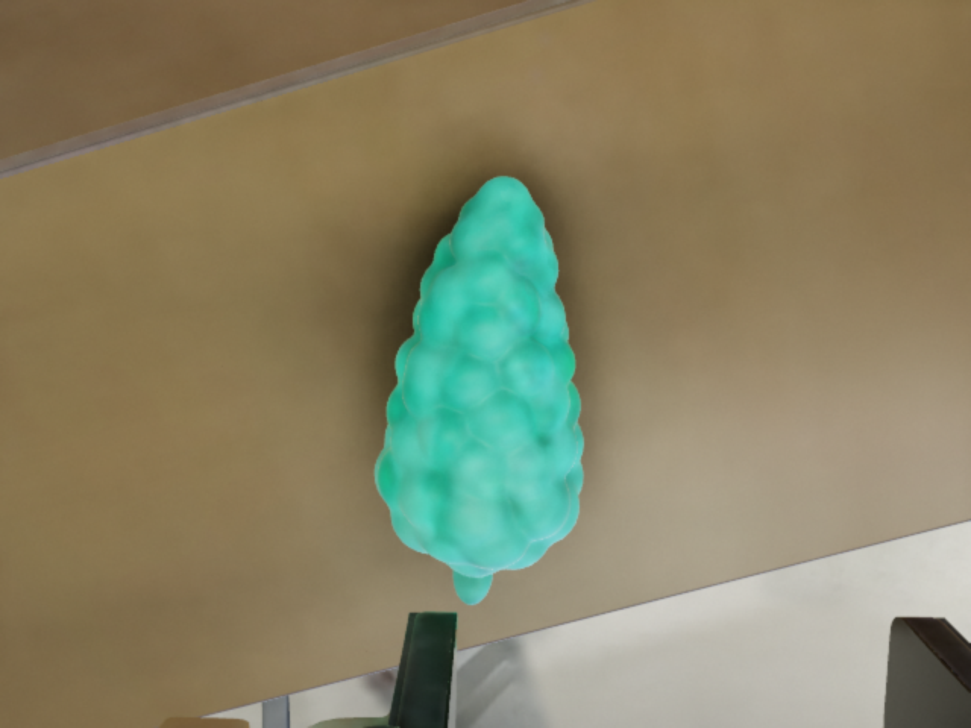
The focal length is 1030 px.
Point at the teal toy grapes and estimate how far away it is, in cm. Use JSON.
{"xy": [499, 364], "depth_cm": 19.3}
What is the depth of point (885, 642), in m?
1.359
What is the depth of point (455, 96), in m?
0.200
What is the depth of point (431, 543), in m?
0.201
